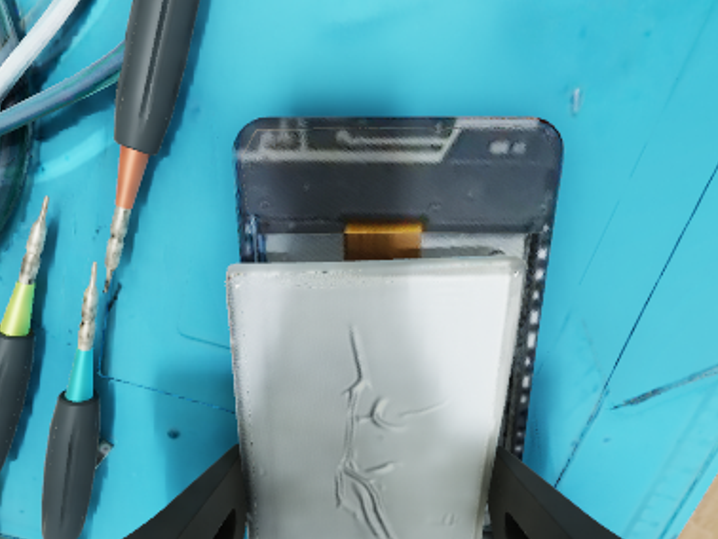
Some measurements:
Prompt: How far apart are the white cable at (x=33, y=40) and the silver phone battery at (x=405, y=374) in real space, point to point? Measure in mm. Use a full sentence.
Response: A string stretched from the white cable at (x=33, y=40) to the silver phone battery at (x=405, y=374) would measure 106 mm.

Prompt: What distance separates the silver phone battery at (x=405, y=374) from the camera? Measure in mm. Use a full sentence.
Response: From the lens, the silver phone battery at (x=405, y=374) is about 88 mm away.

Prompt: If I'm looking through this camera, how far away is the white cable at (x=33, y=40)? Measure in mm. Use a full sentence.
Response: Measured from the camera, the white cable at (x=33, y=40) is 87 mm away.

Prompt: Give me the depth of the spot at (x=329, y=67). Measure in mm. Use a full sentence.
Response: The spot at (x=329, y=67) appears at a camera distance of 98 mm.

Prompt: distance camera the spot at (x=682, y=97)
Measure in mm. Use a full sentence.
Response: The depth of the spot at (x=682, y=97) is 101 mm.

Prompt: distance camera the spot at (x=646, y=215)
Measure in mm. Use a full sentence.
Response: The spot at (x=646, y=215) appears at a camera distance of 106 mm.

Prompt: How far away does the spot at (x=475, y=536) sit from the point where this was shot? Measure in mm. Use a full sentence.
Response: As far as I can tell, the spot at (x=475, y=536) is 99 mm from the camera.

